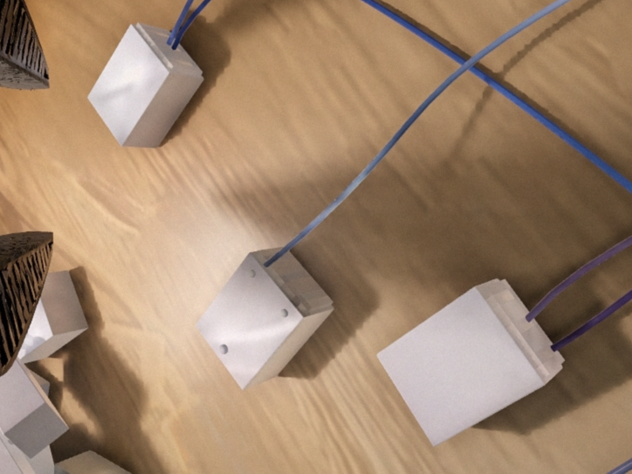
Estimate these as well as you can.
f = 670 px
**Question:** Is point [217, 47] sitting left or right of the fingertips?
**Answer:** right

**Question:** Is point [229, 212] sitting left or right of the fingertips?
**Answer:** right

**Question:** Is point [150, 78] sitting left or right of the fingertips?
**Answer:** right

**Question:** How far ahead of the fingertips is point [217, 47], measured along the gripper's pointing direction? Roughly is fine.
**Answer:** about 2 cm

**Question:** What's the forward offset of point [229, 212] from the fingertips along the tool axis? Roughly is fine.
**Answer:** about 2 cm

